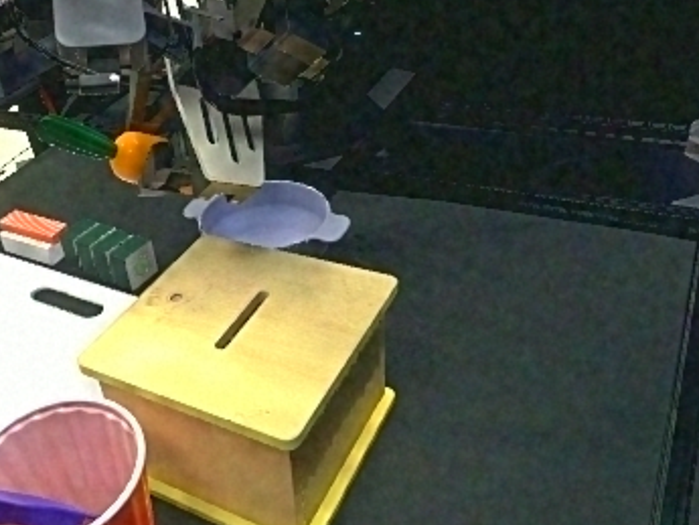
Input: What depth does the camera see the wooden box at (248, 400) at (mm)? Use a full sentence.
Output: Along the camera's viewing axis, the wooden box at (248, 400) is 392 mm out.
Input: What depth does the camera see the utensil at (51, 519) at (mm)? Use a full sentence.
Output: Along the camera's viewing axis, the utensil at (51, 519) is 366 mm out.
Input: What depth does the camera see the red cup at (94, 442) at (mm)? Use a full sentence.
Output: Along the camera's viewing axis, the red cup at (94, 442) is 405 mm out.
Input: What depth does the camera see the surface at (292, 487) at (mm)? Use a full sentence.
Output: Along the camera's viewing axis, the surface at (292, 487) is 404 mm out.
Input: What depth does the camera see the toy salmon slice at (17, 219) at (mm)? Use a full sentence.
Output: Along the camera's viewing axis, the toy salmon slice at (17, 219) is 700 mm out.
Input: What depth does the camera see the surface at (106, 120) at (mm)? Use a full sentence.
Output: Along the camera's viewing axis, the surface at (106, 120) is 963 mm out.
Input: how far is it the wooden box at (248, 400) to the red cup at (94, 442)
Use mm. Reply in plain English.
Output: Straight-line distance, the wooden box at (248, 400) to the red cup at (94, 442): 99 mm.
